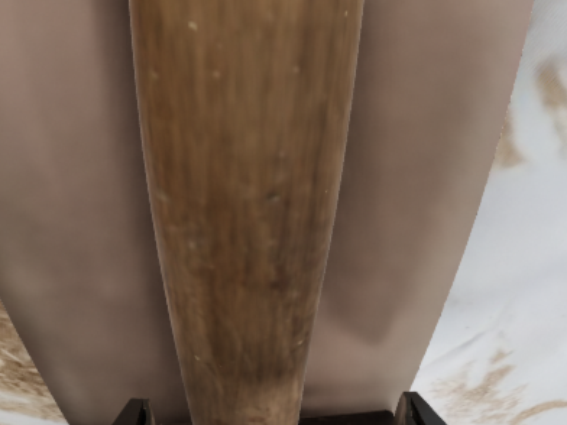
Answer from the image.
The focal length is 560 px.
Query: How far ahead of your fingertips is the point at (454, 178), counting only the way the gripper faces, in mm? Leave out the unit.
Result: 12
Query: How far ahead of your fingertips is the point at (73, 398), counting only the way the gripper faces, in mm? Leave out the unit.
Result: 22
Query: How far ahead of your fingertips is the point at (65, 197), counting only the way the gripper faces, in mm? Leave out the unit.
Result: 11
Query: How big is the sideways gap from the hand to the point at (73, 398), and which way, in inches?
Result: left 2.3
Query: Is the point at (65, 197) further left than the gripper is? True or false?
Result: True.
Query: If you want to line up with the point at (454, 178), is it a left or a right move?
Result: right
